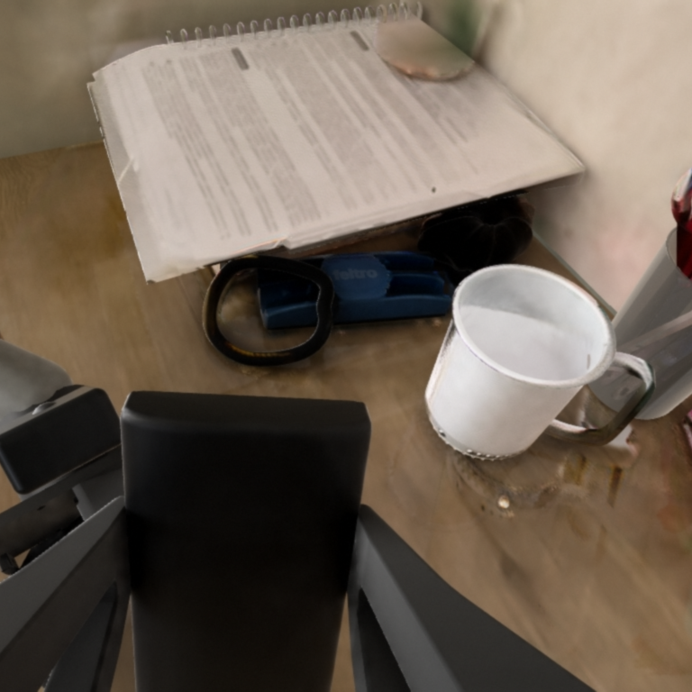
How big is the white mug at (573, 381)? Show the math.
Real size: about 11.5 cm
Endpoints: (442, 344), (646, 403)
Size in the image = sqrt((646 - 442)^2 + (403 - 344)^2) = 212 px
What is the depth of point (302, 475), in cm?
9.4
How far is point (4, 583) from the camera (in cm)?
7.1
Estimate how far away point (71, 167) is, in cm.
53.9
